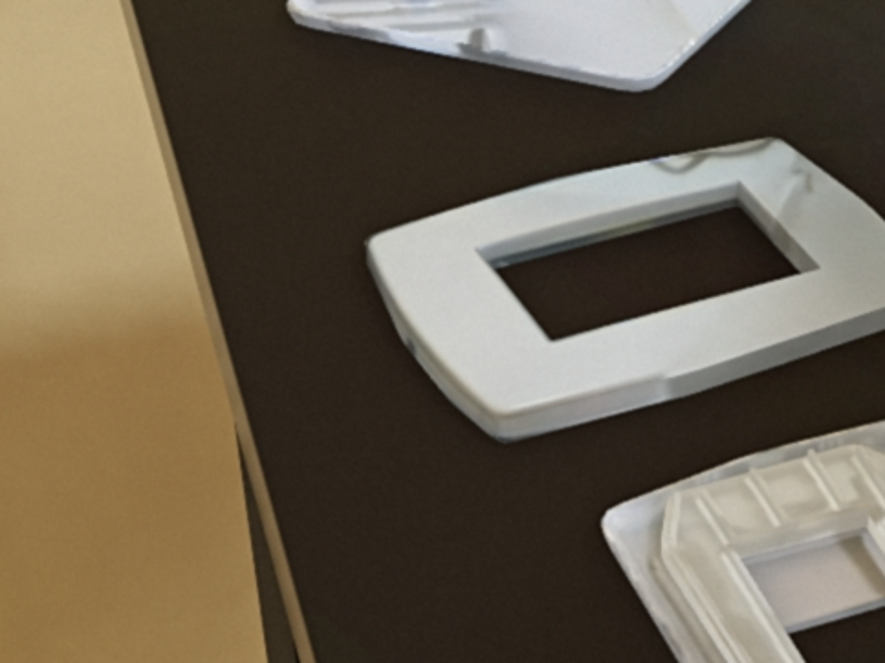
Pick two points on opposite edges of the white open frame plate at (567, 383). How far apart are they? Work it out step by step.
Real size ~ 11.9 cm
Edge pixels: (410, 350), (873, 211)
Size in pixels = sqrt((873 - 410)**2 + (350 - 211)**2) = 483 px
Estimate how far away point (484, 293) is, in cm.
67.4
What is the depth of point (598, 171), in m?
0.713
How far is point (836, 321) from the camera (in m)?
0.664
